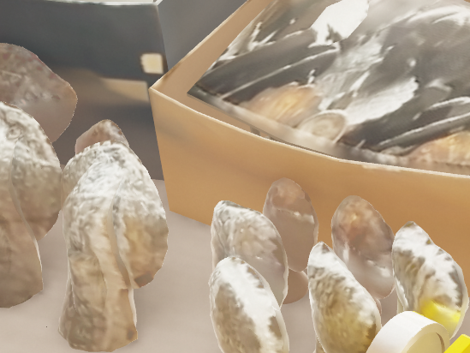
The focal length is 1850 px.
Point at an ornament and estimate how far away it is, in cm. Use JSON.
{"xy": [99, 254], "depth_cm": 145.6}
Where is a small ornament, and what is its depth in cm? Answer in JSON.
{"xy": [343, 314], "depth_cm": 138.5}
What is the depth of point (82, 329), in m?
1.489
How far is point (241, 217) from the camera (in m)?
1.447
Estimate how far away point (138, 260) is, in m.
1.469
